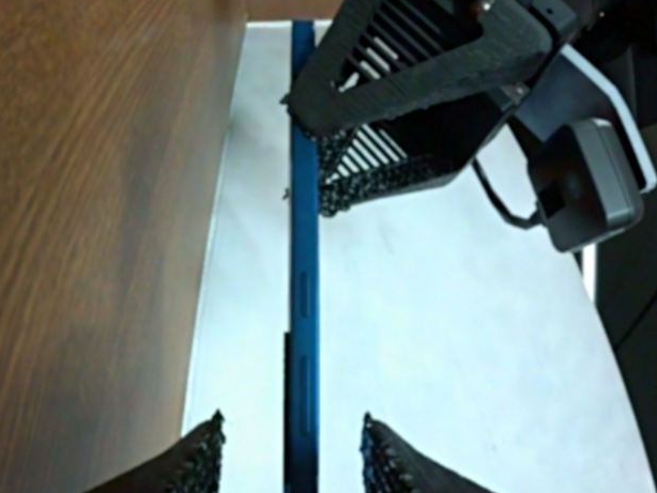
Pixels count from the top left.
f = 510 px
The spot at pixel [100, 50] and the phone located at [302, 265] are 6 in apart.
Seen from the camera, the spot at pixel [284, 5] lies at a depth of 32 in.
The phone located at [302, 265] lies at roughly 5 in from the camera.
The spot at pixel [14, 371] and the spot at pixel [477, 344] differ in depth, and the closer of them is the spot at pixel [14, 371].
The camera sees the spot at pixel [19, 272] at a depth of 5 in.
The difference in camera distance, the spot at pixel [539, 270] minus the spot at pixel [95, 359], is 10 in.
